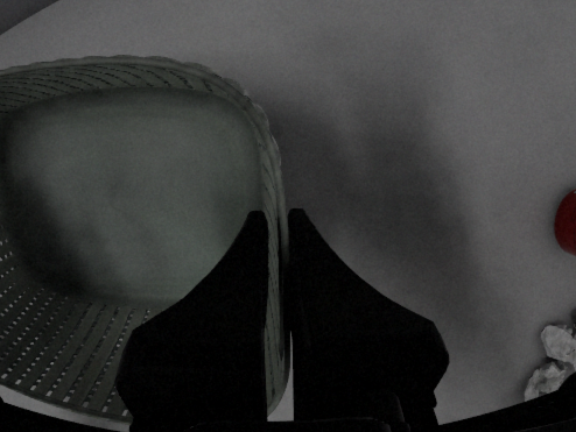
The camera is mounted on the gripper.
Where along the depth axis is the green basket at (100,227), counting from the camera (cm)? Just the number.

20.2

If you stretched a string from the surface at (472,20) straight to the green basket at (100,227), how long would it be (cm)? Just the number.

29.6

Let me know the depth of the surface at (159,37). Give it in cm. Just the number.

22.6

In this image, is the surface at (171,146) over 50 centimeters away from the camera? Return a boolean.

False

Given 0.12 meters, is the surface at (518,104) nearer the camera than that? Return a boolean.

False

